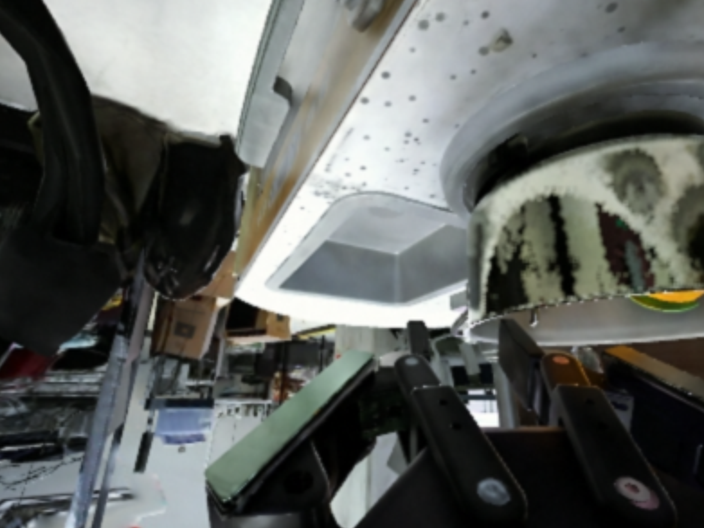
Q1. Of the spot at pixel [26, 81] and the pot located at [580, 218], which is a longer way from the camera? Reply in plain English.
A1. That's the spot at pixel [26, 81].

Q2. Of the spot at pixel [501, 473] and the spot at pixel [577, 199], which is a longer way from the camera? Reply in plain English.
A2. That's the spot at pixel [577, 199].

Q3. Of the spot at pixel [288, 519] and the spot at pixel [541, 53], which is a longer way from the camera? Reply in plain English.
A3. That's the spot at pixel [541, 53].

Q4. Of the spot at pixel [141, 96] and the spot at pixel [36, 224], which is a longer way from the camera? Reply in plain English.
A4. That's the spot at pixel [141, 96].

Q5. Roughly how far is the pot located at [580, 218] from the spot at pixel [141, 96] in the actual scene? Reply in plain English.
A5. Estimated: 1088 mm.

